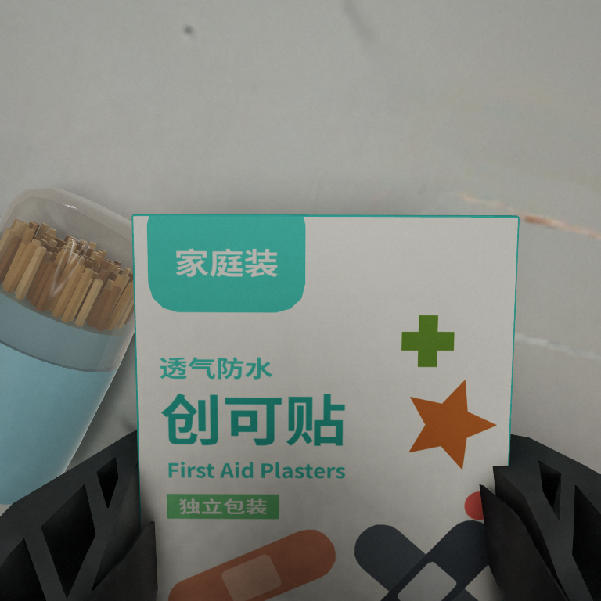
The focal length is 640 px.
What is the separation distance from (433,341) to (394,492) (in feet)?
0.092

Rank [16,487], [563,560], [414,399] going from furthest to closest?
[16,487] > [414,399] > [563,560]

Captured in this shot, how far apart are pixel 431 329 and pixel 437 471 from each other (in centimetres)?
2.6

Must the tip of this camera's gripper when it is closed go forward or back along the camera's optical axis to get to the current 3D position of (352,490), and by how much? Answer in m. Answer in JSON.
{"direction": "back", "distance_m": 0.019}

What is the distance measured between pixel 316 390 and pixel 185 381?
23mm

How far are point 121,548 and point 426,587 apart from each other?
0.055 meters

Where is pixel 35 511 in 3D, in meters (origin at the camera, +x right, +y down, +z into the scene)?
(-0.042, 0.034, 0.102)

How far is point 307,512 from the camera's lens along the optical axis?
0.378ft

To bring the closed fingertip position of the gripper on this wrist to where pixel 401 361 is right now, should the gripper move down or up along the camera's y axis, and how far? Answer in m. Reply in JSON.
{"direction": "up", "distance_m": 0.021}

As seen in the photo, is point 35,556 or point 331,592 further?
point 331,592

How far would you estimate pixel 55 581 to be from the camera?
8.9 cm

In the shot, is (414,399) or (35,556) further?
(414,399)

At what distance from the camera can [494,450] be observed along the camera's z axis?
0.114m

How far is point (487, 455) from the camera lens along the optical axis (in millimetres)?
114

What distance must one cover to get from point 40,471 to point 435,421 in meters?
0.108

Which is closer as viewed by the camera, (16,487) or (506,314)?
(506,314)

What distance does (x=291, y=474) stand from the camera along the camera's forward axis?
11.5 cm

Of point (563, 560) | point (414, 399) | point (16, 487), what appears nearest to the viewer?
point (563, 560)

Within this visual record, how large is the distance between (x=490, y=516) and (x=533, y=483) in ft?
0.033

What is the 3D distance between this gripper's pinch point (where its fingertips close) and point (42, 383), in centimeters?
7.1

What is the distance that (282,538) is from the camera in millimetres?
116

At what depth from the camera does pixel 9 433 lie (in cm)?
15.6

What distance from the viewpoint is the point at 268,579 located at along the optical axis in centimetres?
11.7

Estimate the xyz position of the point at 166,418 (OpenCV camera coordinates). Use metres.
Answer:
(-0.024, 0.021, 0.113)

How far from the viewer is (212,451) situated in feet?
0.374

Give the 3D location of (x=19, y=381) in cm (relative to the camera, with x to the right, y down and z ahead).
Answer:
(-6.7, 1.9, 15.4)

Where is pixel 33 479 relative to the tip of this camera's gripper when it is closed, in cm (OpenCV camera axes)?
(-7.3, 1.4, 3.1)
